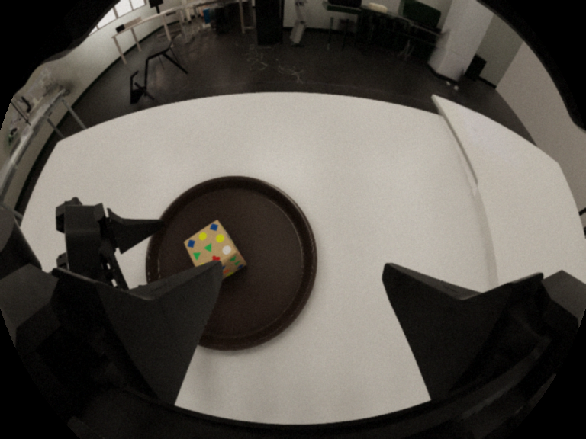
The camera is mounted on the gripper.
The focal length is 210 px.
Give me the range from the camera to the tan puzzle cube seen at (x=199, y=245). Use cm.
24.9 centimeters.
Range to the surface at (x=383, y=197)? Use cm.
35.1 centimeters.
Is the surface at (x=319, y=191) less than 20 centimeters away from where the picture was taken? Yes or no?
No.
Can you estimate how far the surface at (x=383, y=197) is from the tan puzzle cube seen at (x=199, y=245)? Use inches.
12.1 inches.
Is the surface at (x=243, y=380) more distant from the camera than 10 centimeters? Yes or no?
Yes.
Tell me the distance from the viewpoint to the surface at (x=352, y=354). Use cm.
24.9 centimeters.
